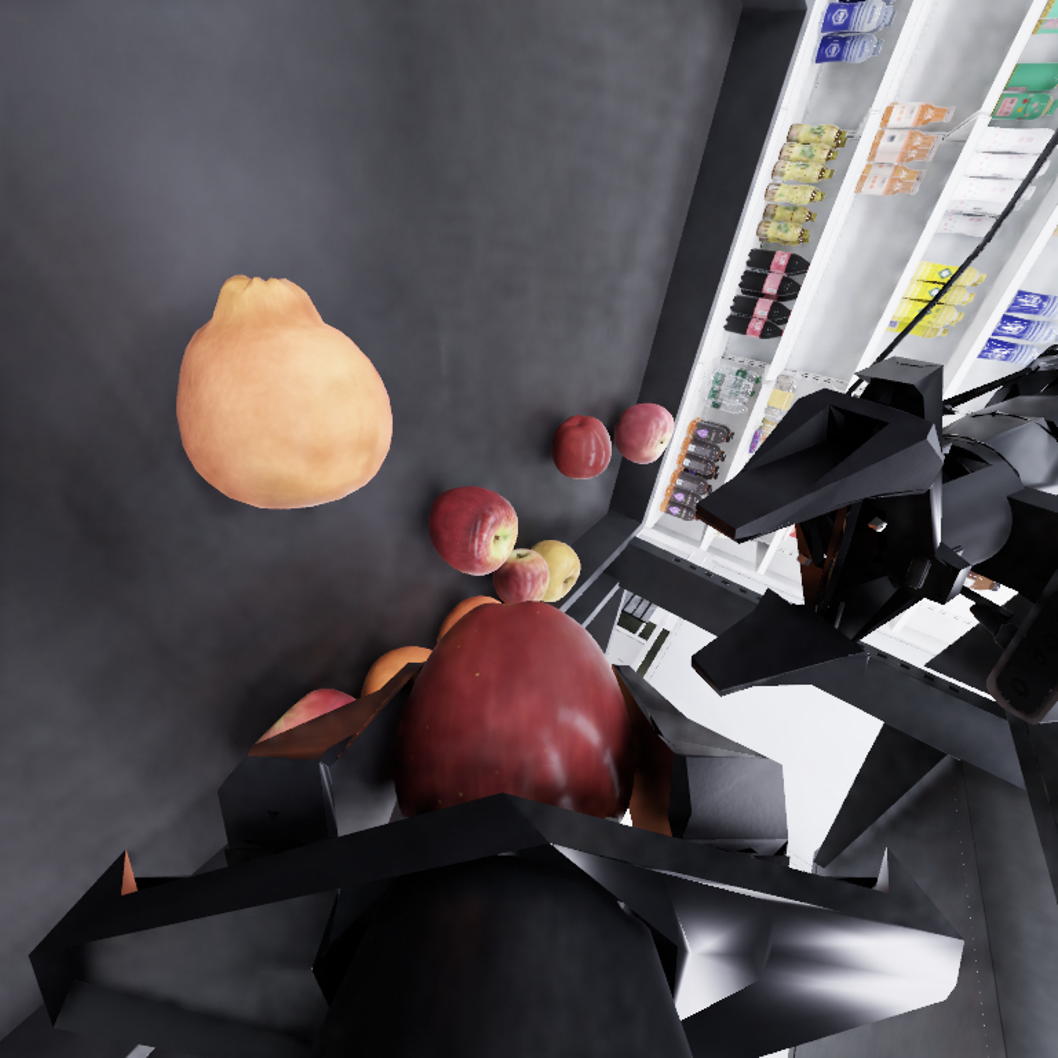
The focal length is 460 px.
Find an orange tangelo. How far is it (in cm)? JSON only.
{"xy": [324, 424], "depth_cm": 19.4}
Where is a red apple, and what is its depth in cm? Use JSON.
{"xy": [646, 420], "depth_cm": 69.4}
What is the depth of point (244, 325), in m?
0.19
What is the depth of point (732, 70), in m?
0.57
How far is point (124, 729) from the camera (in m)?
0.27
